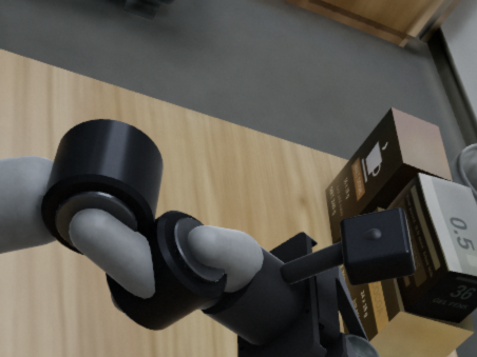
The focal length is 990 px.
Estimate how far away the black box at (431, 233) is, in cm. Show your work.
Physical size ≈ 16.2 cm
Edges: (413, 177), (461, 321)
Size in pixels = √((461 − 413)² + (321 − 177)²) = 152 px
Distance = focal length × physical size / size in pixels = 990 × 16.2 / 152 = 105.5 cm
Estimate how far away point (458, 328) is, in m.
1.050
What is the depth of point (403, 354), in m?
1.080
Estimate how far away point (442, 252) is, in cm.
98.8
